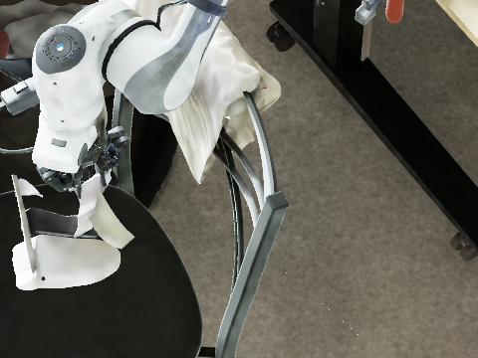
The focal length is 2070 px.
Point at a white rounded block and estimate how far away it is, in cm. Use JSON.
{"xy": [80, 256], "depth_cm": 303.5}
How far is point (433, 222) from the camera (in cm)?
379.2
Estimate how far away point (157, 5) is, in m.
2.975
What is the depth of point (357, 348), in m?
3.671
